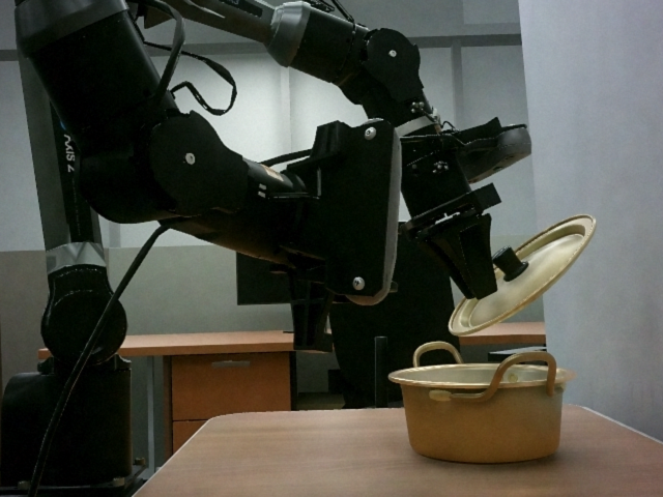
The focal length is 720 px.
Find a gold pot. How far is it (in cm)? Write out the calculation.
Position in the image: (457, 416)
Edges: (403, 398), (561, 412)
Apparent size = √((561 − 403)² + (412 − 398)²) = 159 px
Actual size ≈ 13.4 cm
Distance from the camera = focal length × actual size / apparent size = 720 × 13.4 / 159 = 60.7 cm
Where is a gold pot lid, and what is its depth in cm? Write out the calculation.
Position in the image: (534, 260)
Edges: (448, 326), (594, 217)
Apparent size = √((594 − 448)² + (326 − 217)²) = 182 px
Actual size ≈ 17.0 cm
Distance from the camera = focal length × actual size / apparent size = 720 × 17.0 / 182 = 67.3 cm
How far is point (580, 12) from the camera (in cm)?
84.8
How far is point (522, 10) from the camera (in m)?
1.063
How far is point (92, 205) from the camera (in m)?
0.404
